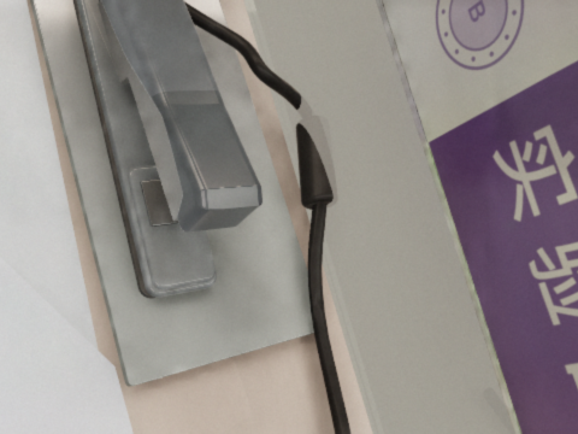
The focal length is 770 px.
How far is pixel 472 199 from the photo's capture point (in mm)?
262

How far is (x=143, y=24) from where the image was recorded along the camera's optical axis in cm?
27.7

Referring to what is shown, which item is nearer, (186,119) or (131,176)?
(186,119)

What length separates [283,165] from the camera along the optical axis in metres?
0.348

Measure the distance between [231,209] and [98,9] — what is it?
0.372 ft

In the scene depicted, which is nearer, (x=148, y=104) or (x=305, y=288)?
(x=148, y=104)

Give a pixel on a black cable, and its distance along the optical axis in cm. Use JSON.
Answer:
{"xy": [317, 198], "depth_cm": 32.8}

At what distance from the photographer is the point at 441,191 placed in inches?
10.70

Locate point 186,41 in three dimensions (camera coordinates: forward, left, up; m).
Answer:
(0.282, 0.038, 0.065)

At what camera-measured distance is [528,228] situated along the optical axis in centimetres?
24.5

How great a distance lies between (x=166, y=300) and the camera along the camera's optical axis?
0.294 meters

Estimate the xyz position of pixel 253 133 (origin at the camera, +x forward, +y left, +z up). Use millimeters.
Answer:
(339, 16, 37)

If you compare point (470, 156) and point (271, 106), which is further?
point (271, 106)

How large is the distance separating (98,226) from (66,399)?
0.213ft

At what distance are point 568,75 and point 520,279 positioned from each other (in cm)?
6.6

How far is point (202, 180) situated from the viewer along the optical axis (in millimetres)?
251

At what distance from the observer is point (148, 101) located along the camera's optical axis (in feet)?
0.913

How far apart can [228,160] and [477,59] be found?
0.088m
